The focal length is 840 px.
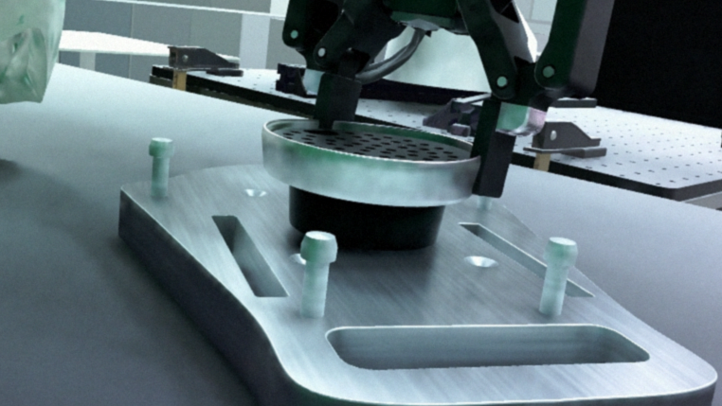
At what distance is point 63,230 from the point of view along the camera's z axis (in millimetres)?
377

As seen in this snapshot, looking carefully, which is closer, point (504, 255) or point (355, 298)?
point (355, 298)

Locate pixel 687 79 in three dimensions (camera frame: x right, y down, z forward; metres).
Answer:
(0.535, -0.203, 1.372)

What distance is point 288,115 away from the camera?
834 millimetres

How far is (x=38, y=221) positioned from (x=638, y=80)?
1236mm

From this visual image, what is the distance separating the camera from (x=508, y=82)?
32.1 cm

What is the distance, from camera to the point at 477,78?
90.8cm

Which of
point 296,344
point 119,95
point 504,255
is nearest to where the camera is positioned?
point 296,344

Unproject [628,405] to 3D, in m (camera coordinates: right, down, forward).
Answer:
(0.070, 0.053, 0.218)

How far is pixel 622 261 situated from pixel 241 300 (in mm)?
253

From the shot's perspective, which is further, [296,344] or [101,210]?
[101,210]

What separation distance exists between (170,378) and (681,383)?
0.477 feet

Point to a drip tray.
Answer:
(413, 201)

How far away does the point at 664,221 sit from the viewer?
0.548 m

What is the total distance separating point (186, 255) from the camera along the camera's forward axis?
0.295 meters

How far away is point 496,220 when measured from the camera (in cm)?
39.4

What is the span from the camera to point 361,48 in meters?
0.373
